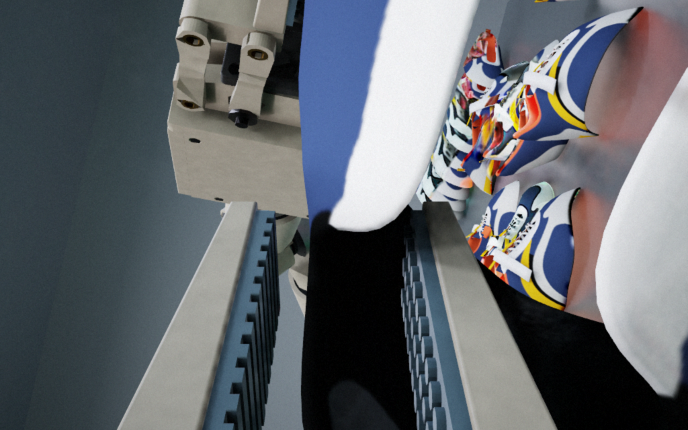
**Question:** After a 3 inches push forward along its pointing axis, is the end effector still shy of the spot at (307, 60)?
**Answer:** nope

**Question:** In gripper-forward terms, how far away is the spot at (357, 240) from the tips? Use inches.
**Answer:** 1.4 inches

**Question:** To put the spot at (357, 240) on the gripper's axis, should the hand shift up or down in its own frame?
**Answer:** down

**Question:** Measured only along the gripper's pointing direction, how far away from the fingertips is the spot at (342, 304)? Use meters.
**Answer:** 0.008 meters

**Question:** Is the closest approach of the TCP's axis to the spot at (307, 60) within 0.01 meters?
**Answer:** nope

